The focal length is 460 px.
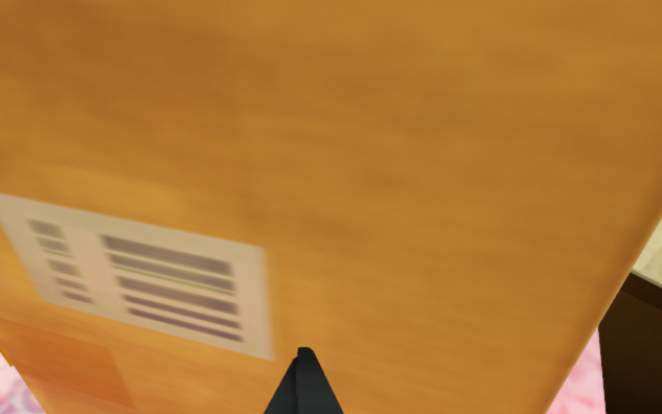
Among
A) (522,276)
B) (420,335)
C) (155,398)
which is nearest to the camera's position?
(522,276)

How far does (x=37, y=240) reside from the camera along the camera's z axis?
15.4cm

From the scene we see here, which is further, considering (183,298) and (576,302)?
(183,298)

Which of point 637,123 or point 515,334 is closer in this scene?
point 637,123

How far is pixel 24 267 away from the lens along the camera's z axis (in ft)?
0.546

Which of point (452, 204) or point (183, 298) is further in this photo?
point (183, 298)

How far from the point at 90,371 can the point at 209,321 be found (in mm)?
90

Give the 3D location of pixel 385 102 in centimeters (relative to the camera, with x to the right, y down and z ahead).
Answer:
(1.1, -2.1, 9.4)

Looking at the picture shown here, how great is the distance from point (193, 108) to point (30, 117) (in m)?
0.051

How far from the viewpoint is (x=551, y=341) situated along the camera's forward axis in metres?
0.121

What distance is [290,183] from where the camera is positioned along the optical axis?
112 mm

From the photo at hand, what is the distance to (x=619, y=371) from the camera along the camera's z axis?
82.7cm

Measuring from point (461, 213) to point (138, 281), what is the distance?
108 millimetres

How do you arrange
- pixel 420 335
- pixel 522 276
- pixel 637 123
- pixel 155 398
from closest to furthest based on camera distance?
pixel 637 123 → pixel 522 276 → pixel 420 335 → pixel 155 398

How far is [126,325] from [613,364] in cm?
90.0

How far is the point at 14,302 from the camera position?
185mm

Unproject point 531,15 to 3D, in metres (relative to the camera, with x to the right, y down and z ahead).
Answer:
(0.033, -0.032, 0.079)

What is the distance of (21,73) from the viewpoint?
0.113 m

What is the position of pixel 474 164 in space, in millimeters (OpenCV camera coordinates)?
(29, -9, 97)

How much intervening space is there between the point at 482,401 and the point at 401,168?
0.085m

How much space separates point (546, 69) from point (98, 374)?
0.211 metres

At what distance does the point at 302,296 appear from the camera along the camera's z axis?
0.136 metres

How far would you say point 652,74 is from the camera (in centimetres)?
8.0
